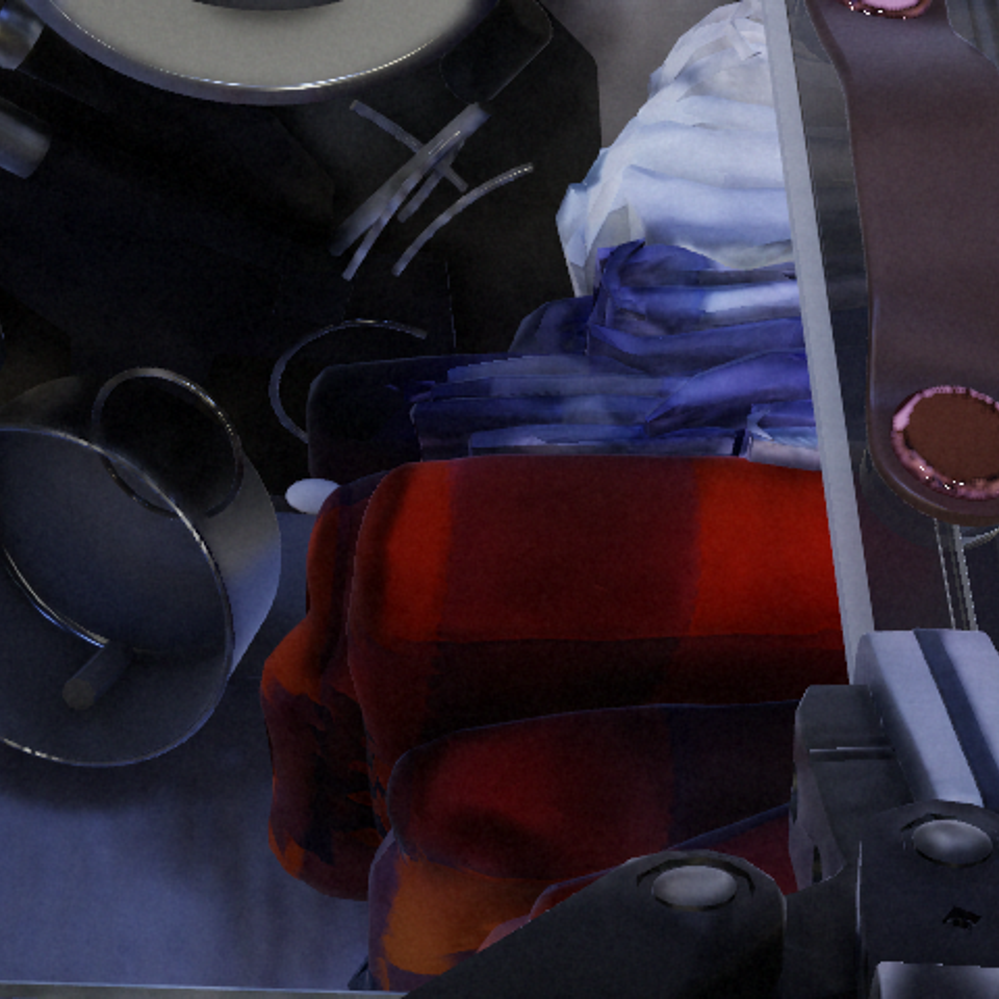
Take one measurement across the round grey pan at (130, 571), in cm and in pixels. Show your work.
Actual size ≈ 8.5 cm
Edges: (0, 407), (176, 746)
Size in the image = √((176 − 0)² + (746 − 407)²) = 382 px
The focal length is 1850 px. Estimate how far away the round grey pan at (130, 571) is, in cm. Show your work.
Depth = focal length × actual size ÷ size in the image = 1850 × 8.5 ÷ 382 = 41.2 cm
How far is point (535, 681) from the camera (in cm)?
31.8
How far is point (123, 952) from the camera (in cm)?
43.9
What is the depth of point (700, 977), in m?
0.108
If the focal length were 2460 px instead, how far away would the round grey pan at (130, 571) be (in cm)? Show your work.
Depth = focal length × actual size ÷ size in the image = 2460 × 8.5 ÷ 382 = 54.7 cm
